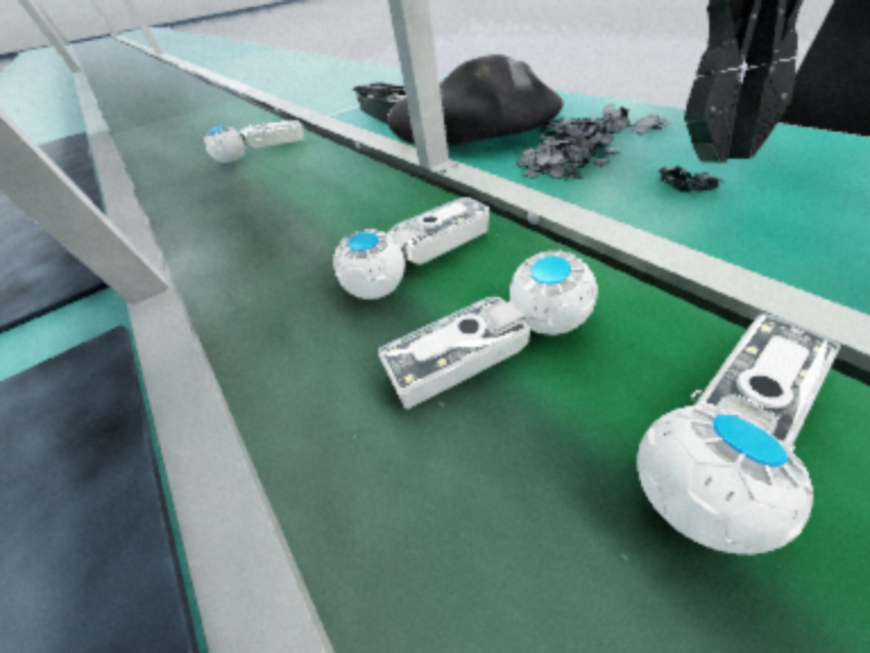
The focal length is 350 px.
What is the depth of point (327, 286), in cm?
36.0
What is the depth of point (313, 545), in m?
0.200
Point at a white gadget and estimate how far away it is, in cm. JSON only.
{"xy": [372, 264], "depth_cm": 30.4}
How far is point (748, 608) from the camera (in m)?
0.162
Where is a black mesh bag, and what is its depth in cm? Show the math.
Pixel: (474, 107)
Edges: (492, 54), (507, 135)
Size in pixels = sqrt((507 - 492)**2 + (135 - 54)**2) = 82 px
Actual size ~ 12.0 cm
Depth = focal length * actual size / size in pixels = 350 * 12.0 / 82 = 51.2 cm
